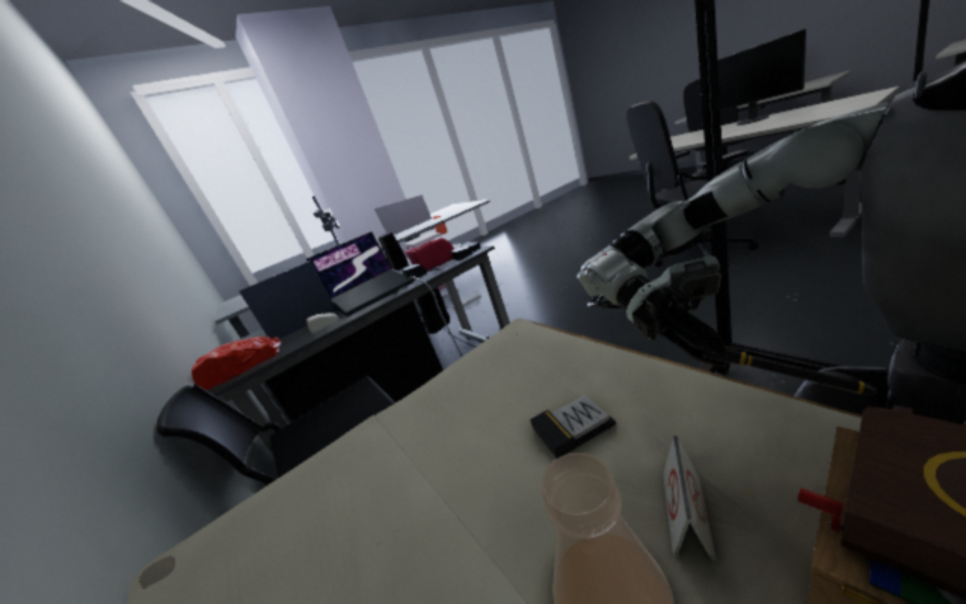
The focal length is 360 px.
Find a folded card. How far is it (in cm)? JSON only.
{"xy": [692, 502], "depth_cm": 33.5}
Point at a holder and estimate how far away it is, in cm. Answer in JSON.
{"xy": [553, 428], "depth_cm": 50.8}
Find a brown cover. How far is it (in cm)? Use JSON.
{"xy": [892, 493], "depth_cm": 23.6}
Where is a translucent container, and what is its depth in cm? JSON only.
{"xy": [616, 553], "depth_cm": 26.6}
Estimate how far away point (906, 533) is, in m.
0.216
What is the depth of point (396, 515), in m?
0.485
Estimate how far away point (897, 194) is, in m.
0.369
